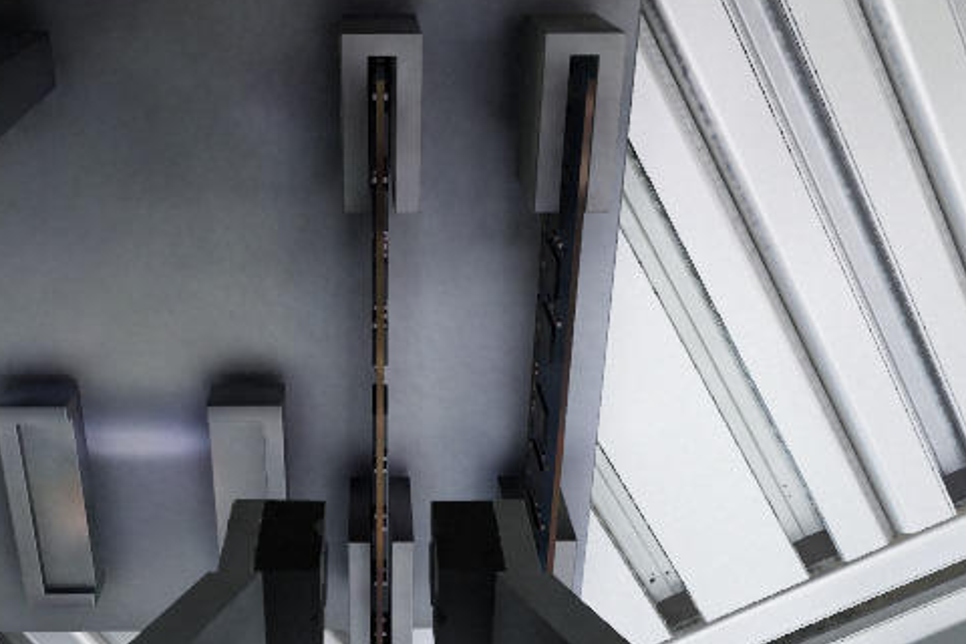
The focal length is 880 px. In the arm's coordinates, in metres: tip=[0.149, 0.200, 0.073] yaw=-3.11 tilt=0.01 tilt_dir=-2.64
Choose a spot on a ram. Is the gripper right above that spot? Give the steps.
Ram: at (379, 488)
Where the gripper would land: (376, 418)
Gap right in the picture ≈ 0.000 m
Gap up in the picture ≈ -0.017 m
Picture right, in the arm's axes = (cos(yaw), sin(yaw)) = (cos(-3.11), sin(-3.11)) = (-1.000, -0.032)
Picture up, in the arm's axes = (-sin(yaw), cos(yaw)) = (0.032, -1.000)
Move = gap right * picture right + gap up * picture up = 0.000 * (-1.000, -0.032) + (-0.017) * (0.032, -1.000) = (-0.001, 0.017) m
New position = tip + move = (0.149, 0.200) + (-0.001, 0.017) = (0.148, 0.217) m
Length of the move = sqrt((-0.001)^2 + 0.017^2) = 0.017 m
Lined up (within 0.02 m)? 0.017 < 0.02, so yes
